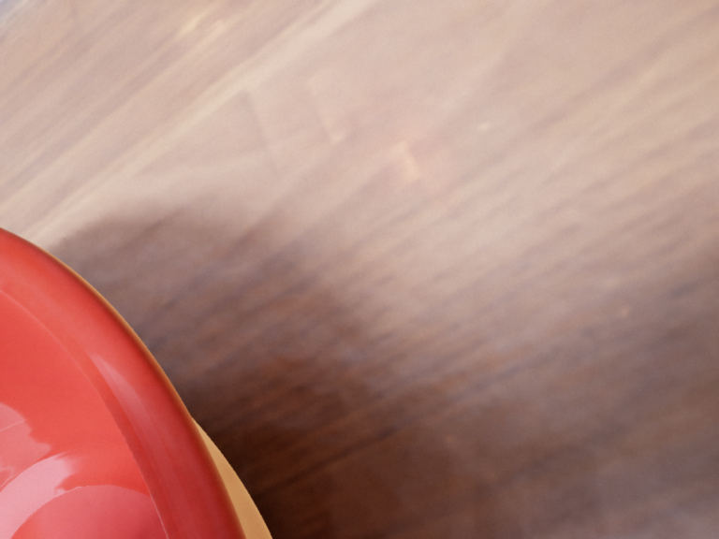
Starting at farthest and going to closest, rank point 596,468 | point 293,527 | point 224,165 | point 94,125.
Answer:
point 94,125, point 224,165, point 293,527, point 596,468

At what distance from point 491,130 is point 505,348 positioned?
38 millimetres

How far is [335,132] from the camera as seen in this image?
13.7 centimetres

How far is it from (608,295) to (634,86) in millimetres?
34

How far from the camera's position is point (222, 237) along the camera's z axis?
0.476ft

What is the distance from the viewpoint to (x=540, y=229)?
115 millimetres

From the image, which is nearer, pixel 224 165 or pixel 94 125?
pixel 224 165

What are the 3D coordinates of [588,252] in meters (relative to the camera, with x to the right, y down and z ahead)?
(0.036, -0.003, 0.110)

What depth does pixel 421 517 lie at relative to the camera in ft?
0.38

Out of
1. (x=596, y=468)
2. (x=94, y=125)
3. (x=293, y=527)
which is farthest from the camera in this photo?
(x=94, y=125)

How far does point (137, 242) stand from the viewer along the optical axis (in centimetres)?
15.6

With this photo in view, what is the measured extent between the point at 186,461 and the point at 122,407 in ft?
0.03

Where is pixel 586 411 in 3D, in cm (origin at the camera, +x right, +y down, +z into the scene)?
(3.4, 2.1, 10.6)

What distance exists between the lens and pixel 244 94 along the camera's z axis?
150 mm

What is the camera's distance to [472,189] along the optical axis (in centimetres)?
12.2

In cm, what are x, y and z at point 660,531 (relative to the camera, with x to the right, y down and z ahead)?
(4.2, 3.6, 9.8)

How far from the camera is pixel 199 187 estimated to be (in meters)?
0.15

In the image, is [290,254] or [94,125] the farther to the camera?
[94,125]

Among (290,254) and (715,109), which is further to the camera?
(290,254)

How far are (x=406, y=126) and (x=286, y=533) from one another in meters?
0.08

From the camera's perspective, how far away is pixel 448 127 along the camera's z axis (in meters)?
0.13

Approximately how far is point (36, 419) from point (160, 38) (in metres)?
0.09
